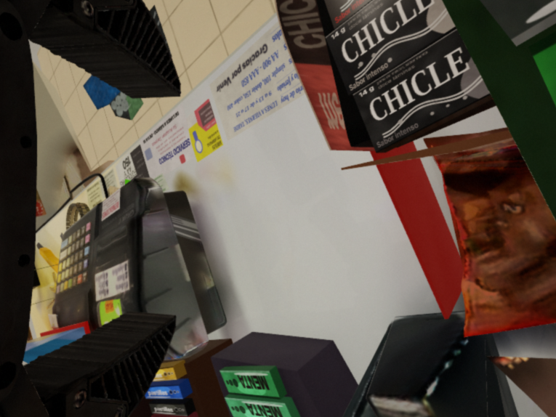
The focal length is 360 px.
Query: Distance from the spot at pixel [403, 128] to the dark gum pack near [432, 83], in centimeters? Reply in plain English.
Result: Straight-line distance, the dark gum pack near [432, 83] to the spot at pixel [403, 128]: 2.2cm.
Query: Please report the distance between the lens and the spot at pixel [429, 319]. Answer in centimeters. Answer in a sentence.
Result: Measured from the camera, the spot at pixel [429, 319] is 28.4cm away.
Query: depth from camera for the spot at pixel [167, 193]
Answer in centimeters. Answer in a sentence.
Result: In this image, the depth of the spot at pixel [167, 193] is roughly 45.4cm.
